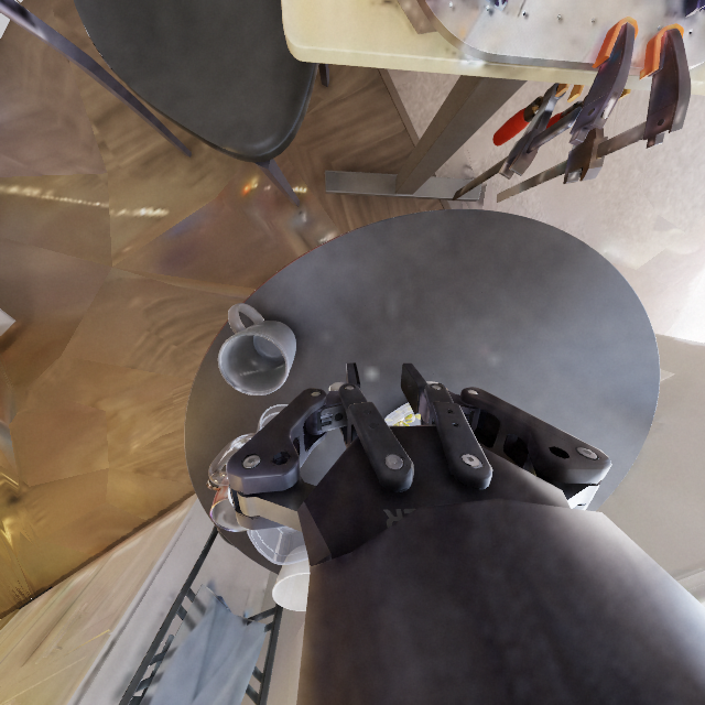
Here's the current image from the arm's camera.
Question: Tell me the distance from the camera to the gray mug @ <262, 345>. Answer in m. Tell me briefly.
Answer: The gray mug @ <262, 345> is at a depth of 0.383 metres.

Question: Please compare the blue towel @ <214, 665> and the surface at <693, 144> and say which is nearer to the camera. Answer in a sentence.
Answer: The nearer to the camera, of the blue towel @ <214, 665> and the surface at <693, 144>, is the blue towel @ <214, 665>.

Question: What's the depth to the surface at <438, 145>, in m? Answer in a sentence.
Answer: The camera sees the surface at <438, 145> at a depth of 0.573 metres.

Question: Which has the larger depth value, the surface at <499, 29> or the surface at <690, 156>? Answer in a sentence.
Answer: Ranking the surface at <499, 29> and the surface at <690, 156> by depth, the farther comes out as the surface at <690, 156>.

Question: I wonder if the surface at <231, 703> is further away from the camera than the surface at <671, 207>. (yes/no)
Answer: No

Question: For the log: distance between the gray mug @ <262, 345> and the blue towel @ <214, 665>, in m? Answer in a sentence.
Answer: From the gray mug @ <262, 345> to the blue towel @ <214, 665> it is 1.257 metres.

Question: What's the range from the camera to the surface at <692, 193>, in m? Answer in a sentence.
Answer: The surface at <692, 193> lies at roughly 1.022 metres from the camera.

